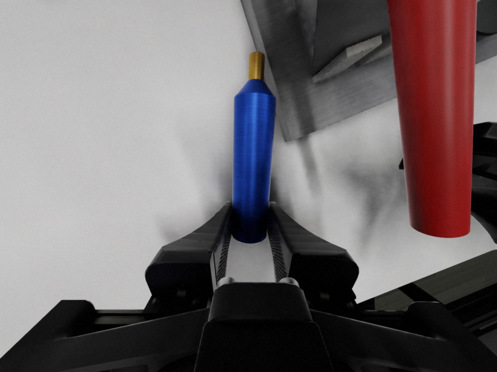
Q: The length of the blue cylinder is what?
A: 0.123 meters.
Q: Would you mind estimating how wide the blue cylinder is?
A: Around 0.027 meters across.
Q: I want to know how far the blue cylinder is from the camera.
A: About 0.102 meters from the camera.
